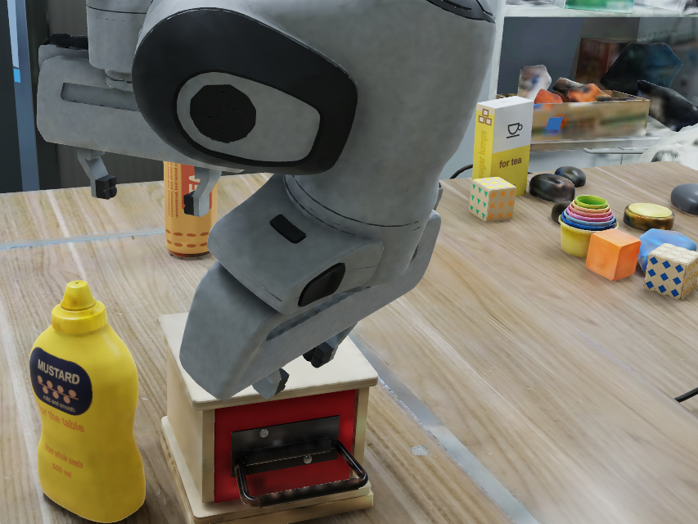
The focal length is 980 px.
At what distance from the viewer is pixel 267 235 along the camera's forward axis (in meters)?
0.529

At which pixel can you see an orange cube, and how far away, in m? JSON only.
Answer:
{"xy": [610, 254], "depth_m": 1.388}

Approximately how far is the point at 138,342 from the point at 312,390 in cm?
37.6

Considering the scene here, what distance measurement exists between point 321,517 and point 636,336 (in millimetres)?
587

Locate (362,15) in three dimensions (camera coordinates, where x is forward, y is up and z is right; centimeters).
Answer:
(46.6, 11.7, 0.7)

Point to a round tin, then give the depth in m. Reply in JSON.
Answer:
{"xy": [636, 220], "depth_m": 1.590}

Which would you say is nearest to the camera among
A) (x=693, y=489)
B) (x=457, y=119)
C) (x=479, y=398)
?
(x=457, y=119)

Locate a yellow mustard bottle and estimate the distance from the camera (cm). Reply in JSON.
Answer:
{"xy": [87, 423], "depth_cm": 75.1}

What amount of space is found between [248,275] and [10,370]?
22.80 inches

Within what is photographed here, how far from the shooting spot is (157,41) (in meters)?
0.469

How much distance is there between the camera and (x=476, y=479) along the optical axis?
2.845 ft

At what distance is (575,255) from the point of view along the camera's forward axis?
147.0 centimetres

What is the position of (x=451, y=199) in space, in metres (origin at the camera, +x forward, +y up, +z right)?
(1.693, 0.108, 0.177)

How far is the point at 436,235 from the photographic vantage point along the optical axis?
0.660 metres

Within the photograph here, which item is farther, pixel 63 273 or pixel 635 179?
pixel 635 179

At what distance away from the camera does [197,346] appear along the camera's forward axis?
552 mm

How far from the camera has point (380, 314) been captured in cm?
116.7

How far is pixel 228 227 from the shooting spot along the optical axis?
0.531m

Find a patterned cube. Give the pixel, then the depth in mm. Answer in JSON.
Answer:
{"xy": [487, 200], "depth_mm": 1579}

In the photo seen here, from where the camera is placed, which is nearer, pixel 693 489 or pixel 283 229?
pixel 283 229

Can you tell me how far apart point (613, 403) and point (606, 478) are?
0.138 m
